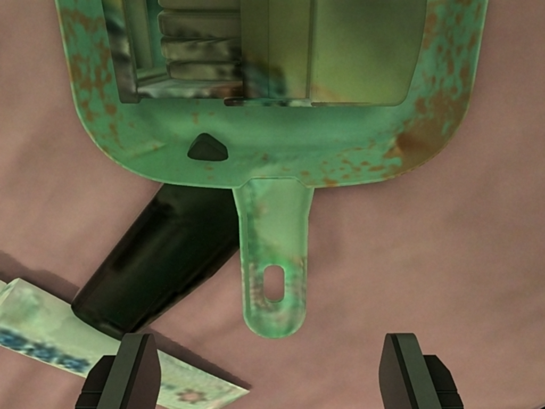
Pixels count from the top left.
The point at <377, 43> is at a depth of 15cm.
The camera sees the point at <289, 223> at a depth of 20cm.
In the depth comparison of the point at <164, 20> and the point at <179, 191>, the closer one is the point at <164, 20>.
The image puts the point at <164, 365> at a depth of 27cm.
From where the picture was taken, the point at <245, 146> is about 21cm away.
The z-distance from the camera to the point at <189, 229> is 22cm.
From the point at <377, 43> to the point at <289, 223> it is 8cm.
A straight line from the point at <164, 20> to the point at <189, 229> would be 10cm long.
